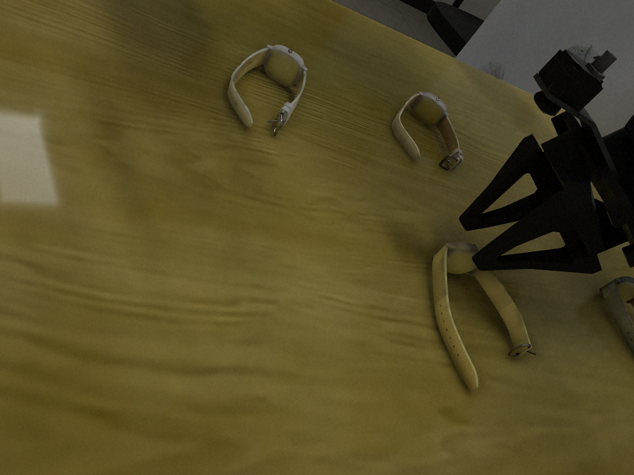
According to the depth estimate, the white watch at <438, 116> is 618 millimeters from the camera.
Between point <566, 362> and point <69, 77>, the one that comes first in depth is point <69, 77>.
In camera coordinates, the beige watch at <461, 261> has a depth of 448 millimeters.
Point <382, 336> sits 371 millimeters from the camera.
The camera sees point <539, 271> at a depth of 546 millimeters.
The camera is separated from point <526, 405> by 404 millimeters.
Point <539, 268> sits 414 millimeters from the camera.
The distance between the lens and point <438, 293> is 417 millimeters.
